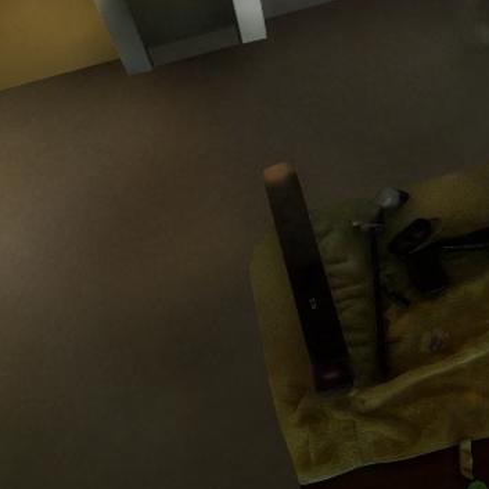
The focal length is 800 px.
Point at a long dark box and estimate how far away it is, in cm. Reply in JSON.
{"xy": [342, 377], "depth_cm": 163.1}
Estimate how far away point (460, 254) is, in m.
1.804
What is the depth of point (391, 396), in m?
1.668
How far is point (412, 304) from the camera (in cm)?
176.0
